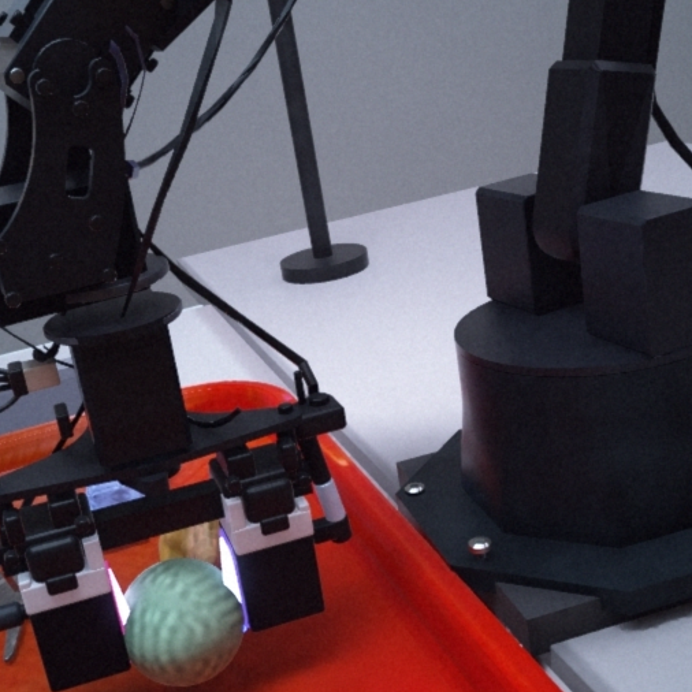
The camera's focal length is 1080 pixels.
> What depth would a depth sensor at the camera report for the spot at (342, 431)?
54.9 cm.
> Which of the spot at (249, 508) and the spot at (235, 14) is at the greater distance from the camera?
The spot at (235, 14).
> Who's farther from the camera here, the spot at (62, 279) or the spot at (151, 89)?
The spot at (151, 89).
> What distance separates the spot at (189, 182) from the green textured ball at (194, 602)?
198.3 cm.
> What's the spatial distance between the spot at (8, 123) and the spot at (249, 508)?
13.6 cm.
> At what distance from the camera does the green textured ball at (194, 602) appear?
33.3 cm.
